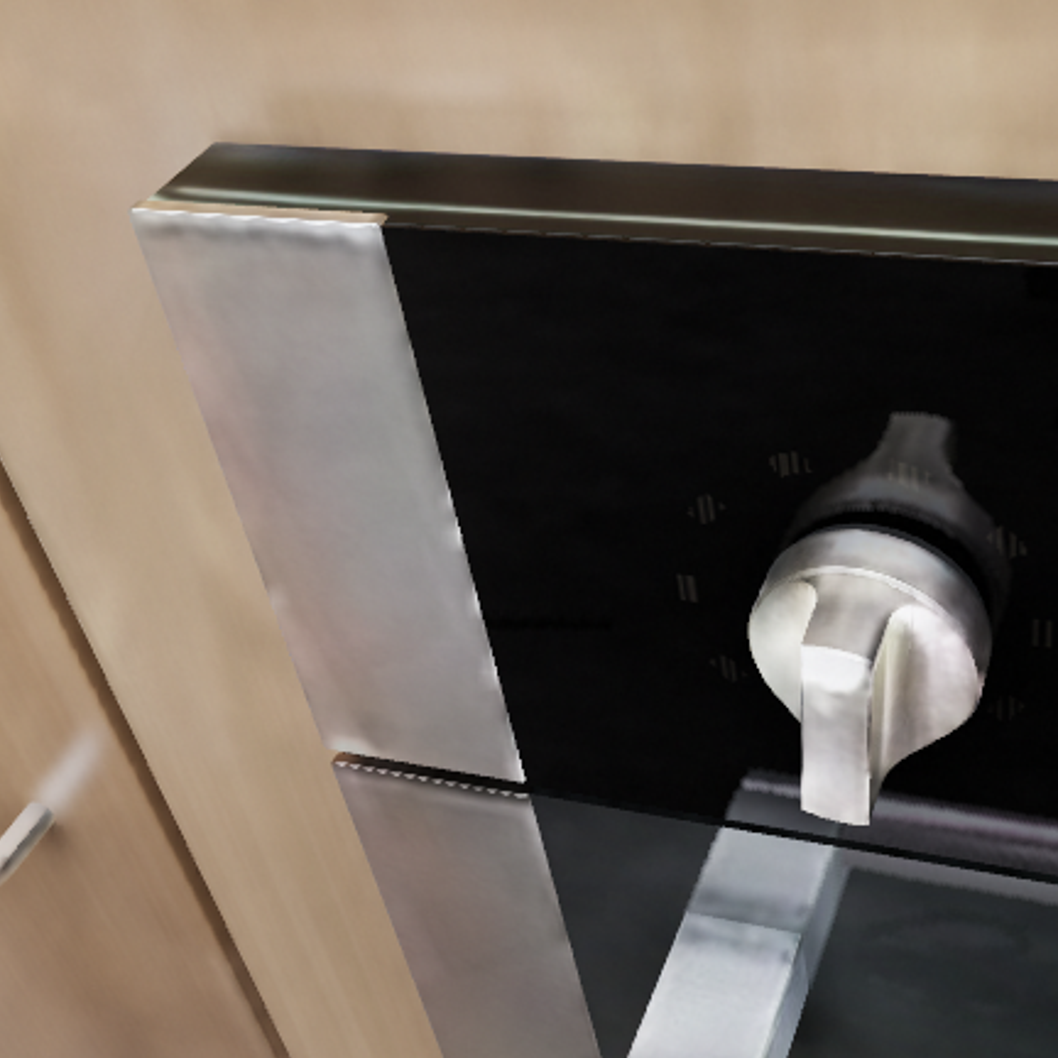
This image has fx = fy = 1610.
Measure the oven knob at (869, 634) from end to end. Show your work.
Physical size ≈ 3.9 cm
Endpoints: (833, 526), (909, 754)
Size in pixels = √((909 - 833)² + (754 - 526)²) = 240 px
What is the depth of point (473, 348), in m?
0.245
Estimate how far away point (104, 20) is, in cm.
25.8
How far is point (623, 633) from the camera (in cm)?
27.4
